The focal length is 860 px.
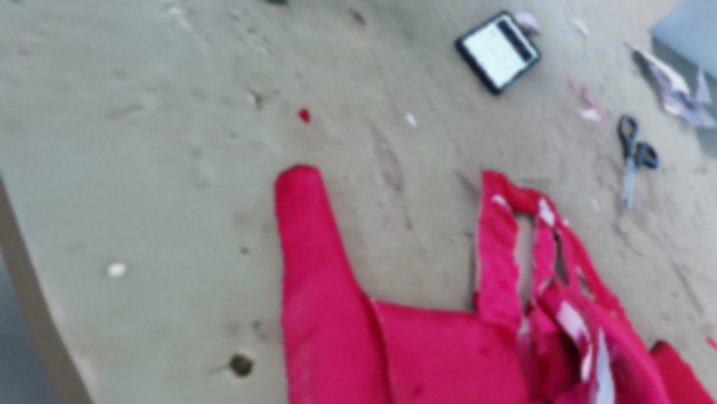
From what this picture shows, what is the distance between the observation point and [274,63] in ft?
2.536

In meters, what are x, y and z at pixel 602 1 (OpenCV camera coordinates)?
(0.414, -0.341, 1.447)

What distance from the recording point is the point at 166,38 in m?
0.702

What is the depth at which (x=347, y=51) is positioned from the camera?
0.858 meters

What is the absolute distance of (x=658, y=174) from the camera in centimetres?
122.3

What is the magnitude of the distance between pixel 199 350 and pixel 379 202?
254 mm

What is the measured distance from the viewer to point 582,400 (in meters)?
0.790

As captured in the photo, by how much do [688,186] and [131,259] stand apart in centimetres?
96.4

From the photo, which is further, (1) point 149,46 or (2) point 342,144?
(2) point 342,144

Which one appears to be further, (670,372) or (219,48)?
(670,372)

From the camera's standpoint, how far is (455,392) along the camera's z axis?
0.667 metres

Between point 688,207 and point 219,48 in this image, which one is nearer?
point 219,48

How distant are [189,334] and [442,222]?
31.6 centimetres

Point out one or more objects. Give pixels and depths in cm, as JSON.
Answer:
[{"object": "smartphone", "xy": [500, 69], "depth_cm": 102.9}]

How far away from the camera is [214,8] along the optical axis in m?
0.760

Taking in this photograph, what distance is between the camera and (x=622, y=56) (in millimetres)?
1376

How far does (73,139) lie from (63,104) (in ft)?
0.090

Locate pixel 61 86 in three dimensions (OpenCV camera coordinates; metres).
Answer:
(-0.196, -0.076, 0.611)
